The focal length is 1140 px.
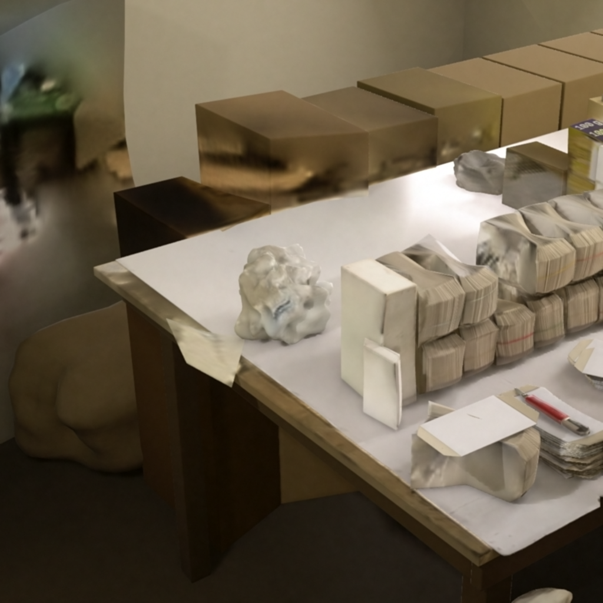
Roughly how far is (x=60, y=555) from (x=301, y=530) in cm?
66.2

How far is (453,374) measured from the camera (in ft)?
6.732

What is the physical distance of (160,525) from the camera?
321.8 cm

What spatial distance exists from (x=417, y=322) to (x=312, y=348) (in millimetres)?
302

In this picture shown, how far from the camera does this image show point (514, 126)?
10.551ft

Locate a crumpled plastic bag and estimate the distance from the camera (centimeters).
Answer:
(277, 276), 218.9 centimeters

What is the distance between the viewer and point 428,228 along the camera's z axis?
8.943 feet

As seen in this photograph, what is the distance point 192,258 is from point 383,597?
103.5cm

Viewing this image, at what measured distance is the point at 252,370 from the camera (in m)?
2.161

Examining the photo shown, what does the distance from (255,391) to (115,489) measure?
1.403 metres

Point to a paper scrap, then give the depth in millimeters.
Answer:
(221, 363), 2182 millimeters

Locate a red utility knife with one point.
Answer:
(572, 426)

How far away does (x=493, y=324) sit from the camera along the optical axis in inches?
82.61

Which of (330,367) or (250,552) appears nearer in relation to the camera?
(330,367)

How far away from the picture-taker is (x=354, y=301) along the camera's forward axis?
200.7 cm

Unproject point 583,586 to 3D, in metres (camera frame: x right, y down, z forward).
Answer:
(0.734, 0.740, 2.963)

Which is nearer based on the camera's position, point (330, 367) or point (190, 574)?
point (330, 367)

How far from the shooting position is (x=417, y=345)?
201.0cm

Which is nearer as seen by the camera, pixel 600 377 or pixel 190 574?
pixel 600 377

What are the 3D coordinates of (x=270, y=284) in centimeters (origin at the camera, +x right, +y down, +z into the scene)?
(-6.0, -3.2, 219.9)
